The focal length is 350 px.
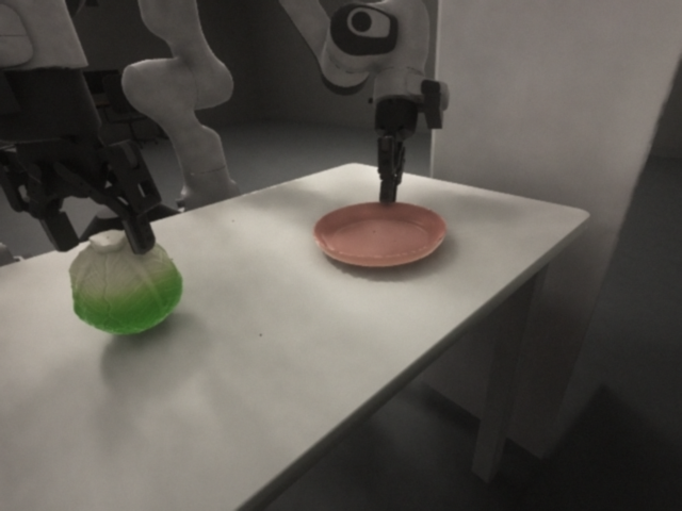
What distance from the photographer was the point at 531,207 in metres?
0.62

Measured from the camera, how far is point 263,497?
0.24 meters

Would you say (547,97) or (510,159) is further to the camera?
(510,159)

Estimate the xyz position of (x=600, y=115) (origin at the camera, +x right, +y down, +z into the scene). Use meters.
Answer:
(0.432, -0.233, 0.580)

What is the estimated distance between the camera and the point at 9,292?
1.628 ft

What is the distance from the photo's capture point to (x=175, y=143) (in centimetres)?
82.6

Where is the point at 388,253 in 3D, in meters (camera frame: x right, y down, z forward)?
(0.069, -0.002, 0.504)

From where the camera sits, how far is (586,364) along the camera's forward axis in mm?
1237

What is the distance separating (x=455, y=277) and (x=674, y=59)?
17.80 inches

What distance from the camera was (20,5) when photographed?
0.774ft

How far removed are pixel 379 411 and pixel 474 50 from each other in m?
1.03

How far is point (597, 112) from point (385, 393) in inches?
23.49

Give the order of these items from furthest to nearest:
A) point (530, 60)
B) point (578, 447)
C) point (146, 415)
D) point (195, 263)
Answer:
point (578, 447)
point (530, 60)
point (195, 263)
point (146, 415)

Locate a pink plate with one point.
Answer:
(390, 234)

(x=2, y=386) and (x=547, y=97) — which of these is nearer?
(x=2, y=386)

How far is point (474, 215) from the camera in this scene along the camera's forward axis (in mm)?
608

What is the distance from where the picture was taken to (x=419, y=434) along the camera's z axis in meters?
1.05

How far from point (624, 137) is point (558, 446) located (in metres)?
0.86
